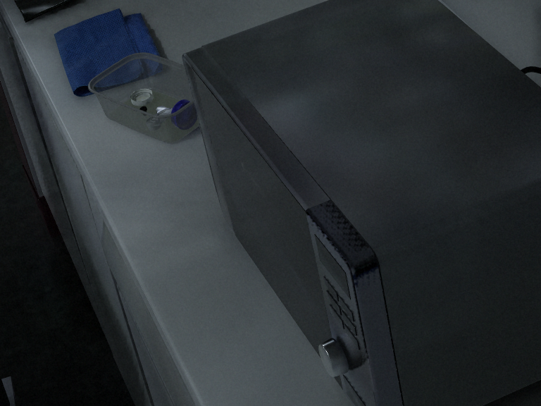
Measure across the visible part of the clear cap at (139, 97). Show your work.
Real size ≈ 3.2 cm
Edges: (131, 100), (152, 93)
Size in the image = √((152 - 131)² + (100 - 93)²) = 22 px
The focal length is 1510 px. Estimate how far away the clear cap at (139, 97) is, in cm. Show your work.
Distance = focal length · real size / size in the image = 1510 · 3.2 / 22 = 219.6 cm
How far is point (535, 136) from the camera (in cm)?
145.1
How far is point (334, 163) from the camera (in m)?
1.472
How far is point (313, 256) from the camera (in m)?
1.461
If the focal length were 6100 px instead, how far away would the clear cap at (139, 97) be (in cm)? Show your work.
Distance = focal length · real size / size in the image = 6100 · 3.2 / 22 = 887.3 cm
